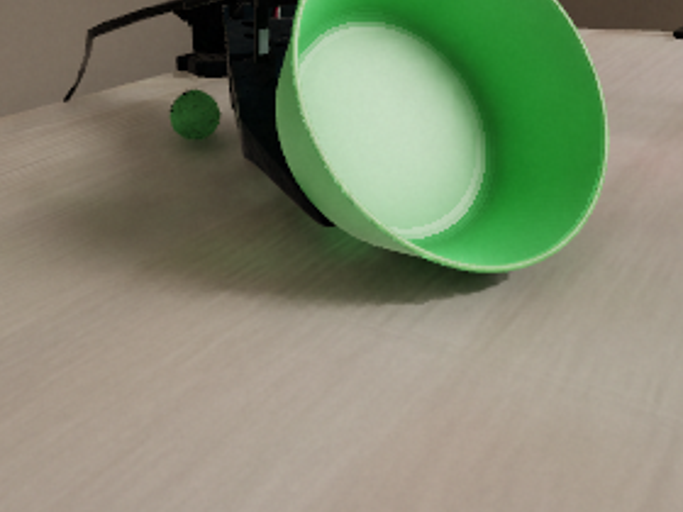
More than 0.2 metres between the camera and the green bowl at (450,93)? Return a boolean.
True
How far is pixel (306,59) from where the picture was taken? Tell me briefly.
0.237 metres.
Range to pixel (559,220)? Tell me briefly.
About 0.235 metres.
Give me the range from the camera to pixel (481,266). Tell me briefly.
0.208 metres or so.
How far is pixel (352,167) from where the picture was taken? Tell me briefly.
0.239 metres from the camera.
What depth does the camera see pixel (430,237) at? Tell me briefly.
Estimated at 0.249 metres.
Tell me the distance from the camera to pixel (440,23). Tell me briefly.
Pixel (440,23) sits about 0.260 metres away.
